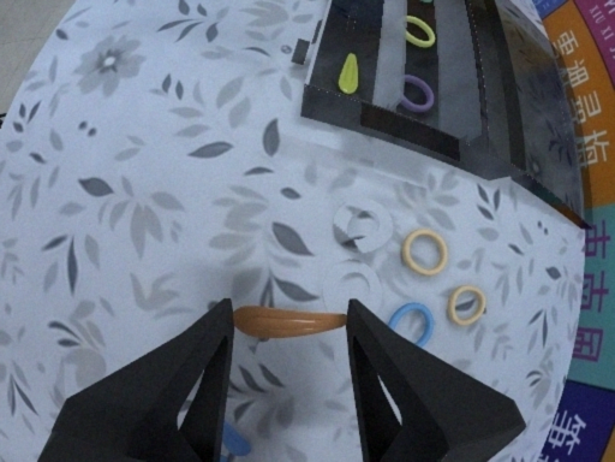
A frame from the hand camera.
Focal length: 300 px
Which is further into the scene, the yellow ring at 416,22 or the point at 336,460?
the yellow ring at 416,22

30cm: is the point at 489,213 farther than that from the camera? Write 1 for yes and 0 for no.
0

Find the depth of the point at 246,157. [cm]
20.9cm

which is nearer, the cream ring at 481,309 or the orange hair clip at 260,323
the orange hair clip

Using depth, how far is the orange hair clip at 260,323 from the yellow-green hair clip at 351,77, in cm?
20.4cm

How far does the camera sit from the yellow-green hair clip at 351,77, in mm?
222mm

